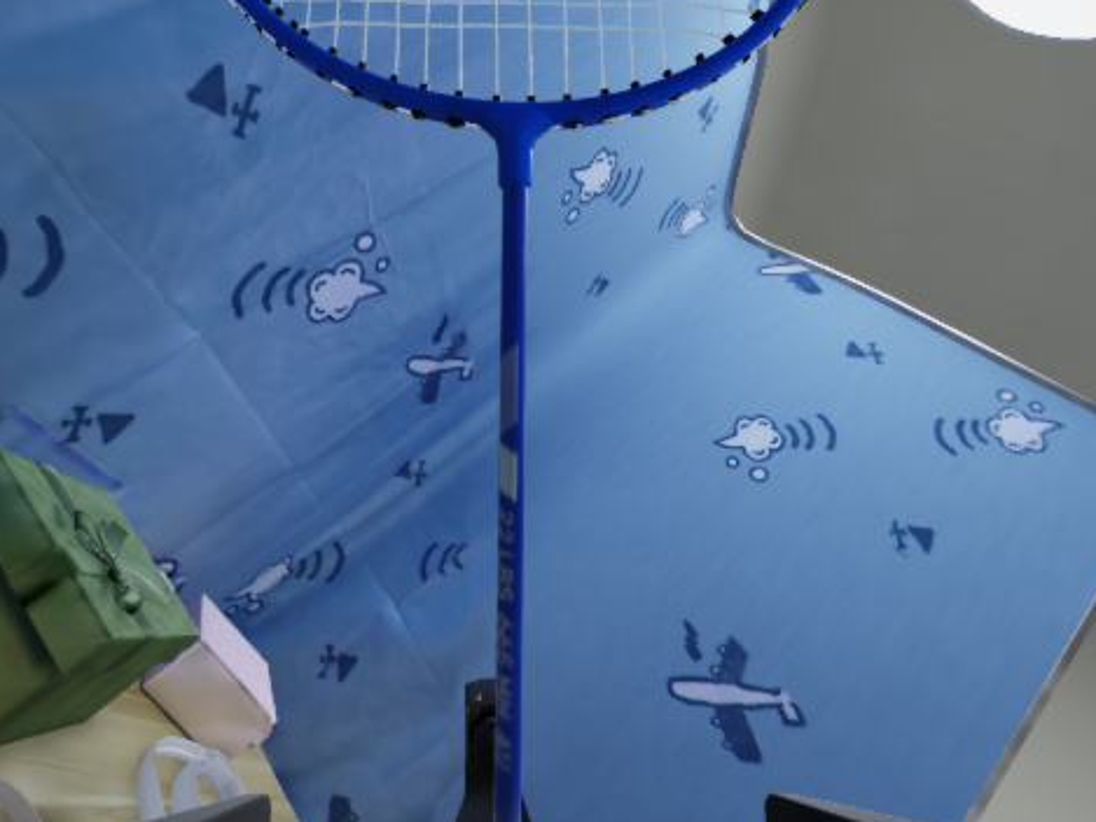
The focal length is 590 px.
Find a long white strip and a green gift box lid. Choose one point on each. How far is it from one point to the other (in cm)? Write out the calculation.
Long white strip: pixel (188, 790), depth ≈ 48.7 cm
Green gift box lid: pixel (38, 526), depth ≈ 37.5 cm
Difference in the image plane ≈ 25.0 cm
Depth difference = 48.7 − 37.5 = 11.2 cm
Distance = √(difference in the image plane² + depth difference²) = √(25.0² + 11.2²) = 27.4 cm
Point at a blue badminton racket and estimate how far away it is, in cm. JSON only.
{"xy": [522, 124], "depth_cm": 16.1}
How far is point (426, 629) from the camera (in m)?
0.783
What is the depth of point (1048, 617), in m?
0.728
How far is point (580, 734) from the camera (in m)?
0.717
